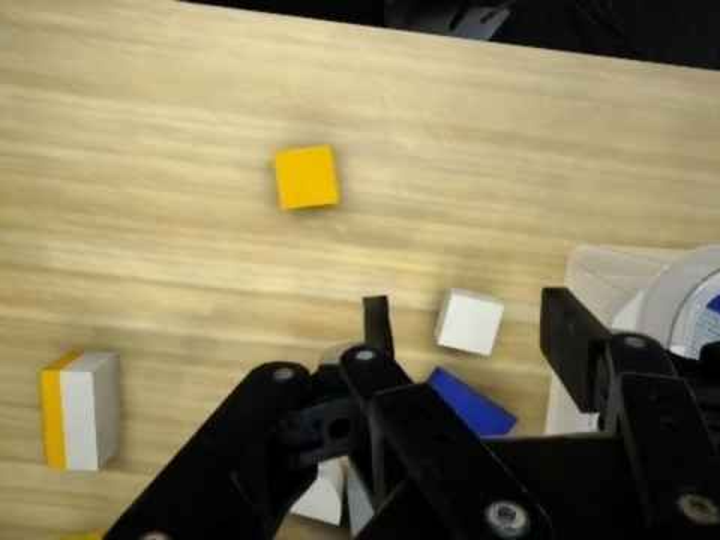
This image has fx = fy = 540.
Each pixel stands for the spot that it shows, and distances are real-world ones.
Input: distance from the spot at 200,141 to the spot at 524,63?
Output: Around 19.4 cm
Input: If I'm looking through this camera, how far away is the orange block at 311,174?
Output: Around 30.0 cm
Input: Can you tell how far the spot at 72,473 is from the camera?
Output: Around 36.9 cm
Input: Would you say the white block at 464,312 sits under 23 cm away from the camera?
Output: Nope
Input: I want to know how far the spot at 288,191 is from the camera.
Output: Around 30.2 cm
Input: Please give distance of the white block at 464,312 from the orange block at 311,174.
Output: Around 11.9 cm
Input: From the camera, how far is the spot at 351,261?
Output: Around 33.5 cm
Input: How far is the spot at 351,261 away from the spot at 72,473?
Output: Around 23.9 cm
